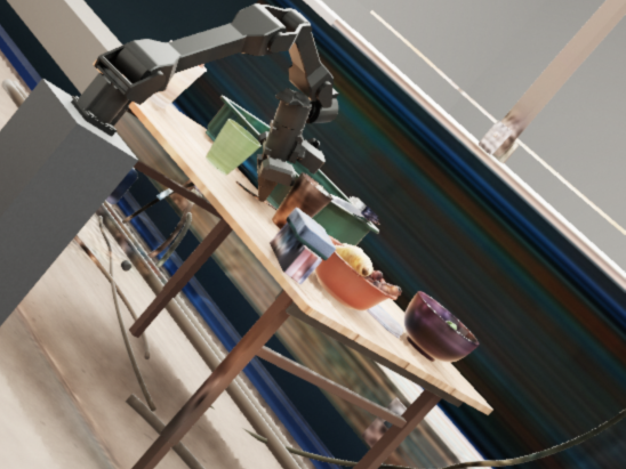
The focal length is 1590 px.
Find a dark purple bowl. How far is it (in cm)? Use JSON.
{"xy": [454, 342], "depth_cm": 277.8}
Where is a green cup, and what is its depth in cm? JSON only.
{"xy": [230, 146], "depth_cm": 289.3}
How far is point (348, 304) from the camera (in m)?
2.659
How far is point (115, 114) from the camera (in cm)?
247.3
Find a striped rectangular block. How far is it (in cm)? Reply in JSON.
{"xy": [288, 258], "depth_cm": 255.7}
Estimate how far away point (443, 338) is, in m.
2.775
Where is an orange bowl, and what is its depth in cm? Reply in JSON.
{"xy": [329, 271], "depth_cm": 265.0}
